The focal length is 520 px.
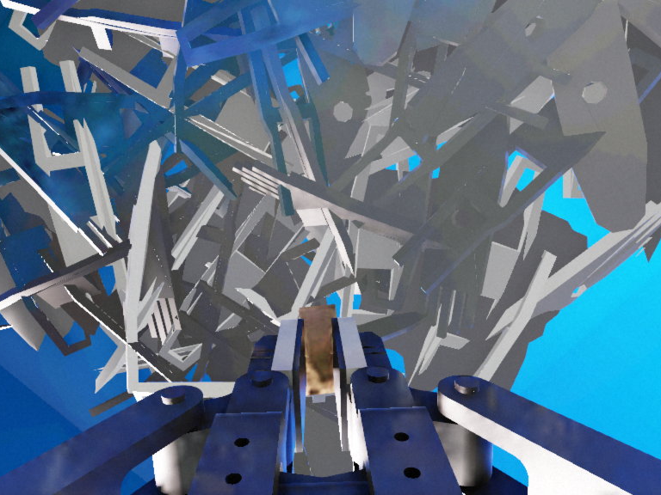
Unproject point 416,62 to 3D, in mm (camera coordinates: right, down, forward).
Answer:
(30, -65, 185)

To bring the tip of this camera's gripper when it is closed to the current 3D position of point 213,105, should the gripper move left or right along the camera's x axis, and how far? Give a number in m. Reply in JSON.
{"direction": "left", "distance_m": 0.038}

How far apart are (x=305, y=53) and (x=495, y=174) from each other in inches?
2.99

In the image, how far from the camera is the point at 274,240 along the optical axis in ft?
0.65

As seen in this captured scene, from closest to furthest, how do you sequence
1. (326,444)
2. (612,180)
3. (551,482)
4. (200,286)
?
1. (551,482)
2. (612,180)
3. (200,286)
4. (326,444)

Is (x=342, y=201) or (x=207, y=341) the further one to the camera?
(x=207, y=341)

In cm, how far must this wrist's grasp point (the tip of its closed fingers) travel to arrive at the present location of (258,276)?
5.4

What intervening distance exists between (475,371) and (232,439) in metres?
0.14

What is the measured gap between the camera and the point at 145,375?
0.21 m

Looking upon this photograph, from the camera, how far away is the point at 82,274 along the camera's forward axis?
0.20 metres

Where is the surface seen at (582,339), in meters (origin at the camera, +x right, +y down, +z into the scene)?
(0.098, 0.036, 0.206)

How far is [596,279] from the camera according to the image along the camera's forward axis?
20.0 cm

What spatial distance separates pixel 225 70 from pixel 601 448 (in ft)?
0.52

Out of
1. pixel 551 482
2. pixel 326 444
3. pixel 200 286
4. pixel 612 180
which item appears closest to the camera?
pixel 551 482

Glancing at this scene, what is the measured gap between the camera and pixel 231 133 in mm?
184

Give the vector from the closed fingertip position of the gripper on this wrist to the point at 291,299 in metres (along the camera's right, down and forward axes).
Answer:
(-0.011, -0.013, 0.042)

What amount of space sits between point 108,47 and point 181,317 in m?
0.10

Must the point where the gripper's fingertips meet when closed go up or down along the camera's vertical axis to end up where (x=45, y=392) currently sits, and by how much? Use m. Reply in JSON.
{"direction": "down", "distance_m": 0.028}

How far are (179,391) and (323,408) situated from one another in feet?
0.36

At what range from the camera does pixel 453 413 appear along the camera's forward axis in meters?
0.11

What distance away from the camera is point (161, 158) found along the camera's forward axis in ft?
0.64

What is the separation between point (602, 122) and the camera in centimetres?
16.9

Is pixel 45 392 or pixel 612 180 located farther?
pixel 45 392

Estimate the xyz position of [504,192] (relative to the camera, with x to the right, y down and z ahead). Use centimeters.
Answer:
(6.2, -2.0, 18.8)

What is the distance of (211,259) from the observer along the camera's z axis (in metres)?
0.20

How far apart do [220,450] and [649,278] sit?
184mm
